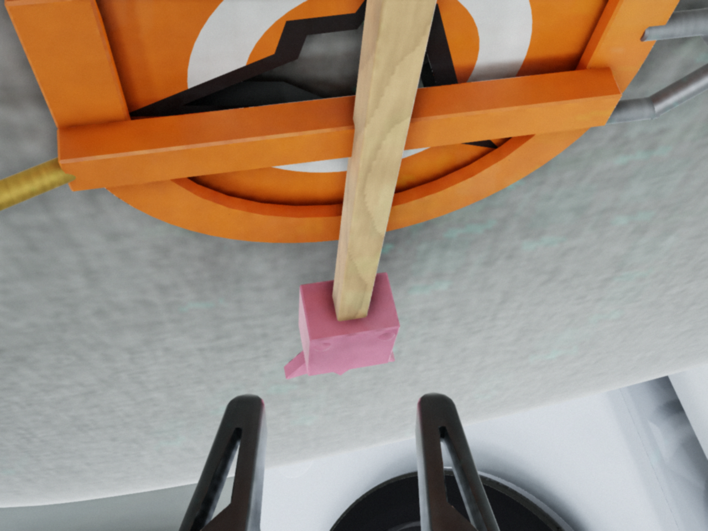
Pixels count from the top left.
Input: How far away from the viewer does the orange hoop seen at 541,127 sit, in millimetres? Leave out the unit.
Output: 96
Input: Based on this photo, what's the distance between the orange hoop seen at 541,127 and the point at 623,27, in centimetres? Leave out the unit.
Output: 1.4
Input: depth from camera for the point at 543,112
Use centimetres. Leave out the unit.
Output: 9.3
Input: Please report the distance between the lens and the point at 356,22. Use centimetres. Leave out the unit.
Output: 8.5
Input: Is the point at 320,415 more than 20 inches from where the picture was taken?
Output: no
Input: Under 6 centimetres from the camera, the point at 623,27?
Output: no
